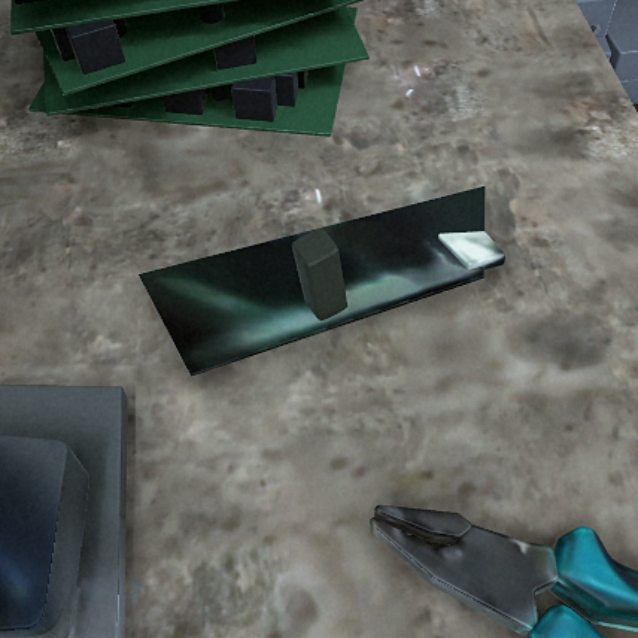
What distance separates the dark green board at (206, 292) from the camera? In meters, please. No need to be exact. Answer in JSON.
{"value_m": 0.32}
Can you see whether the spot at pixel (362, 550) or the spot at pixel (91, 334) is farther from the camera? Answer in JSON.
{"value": "spot at pixel (91, 334)"}
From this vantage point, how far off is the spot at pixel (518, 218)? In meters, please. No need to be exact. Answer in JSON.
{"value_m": 0.34}
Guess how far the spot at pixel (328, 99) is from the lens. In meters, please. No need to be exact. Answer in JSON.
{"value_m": 0.39}
